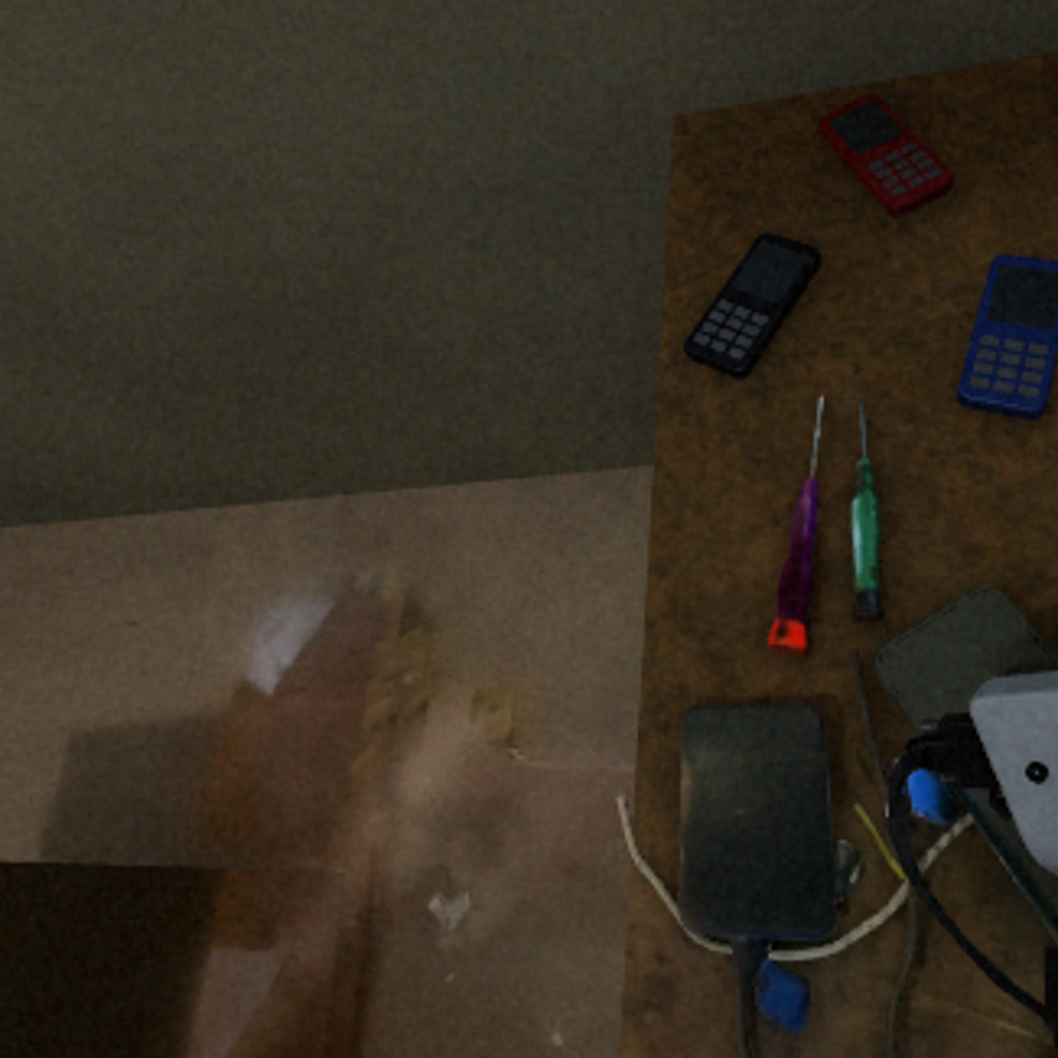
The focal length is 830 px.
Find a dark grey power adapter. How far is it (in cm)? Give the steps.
Location: (737, 766)
Endpoints: (680, 846), (833, 846)
Apparent size = 833 - 680 = 153 px
Real size ≈ 7.3 cm
Depth = focal length × real size / apparent size = 830 × 7.3 / 153 = 39.6 cm
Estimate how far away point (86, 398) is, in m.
1.17
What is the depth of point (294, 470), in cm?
136.7
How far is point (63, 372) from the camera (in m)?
1.11
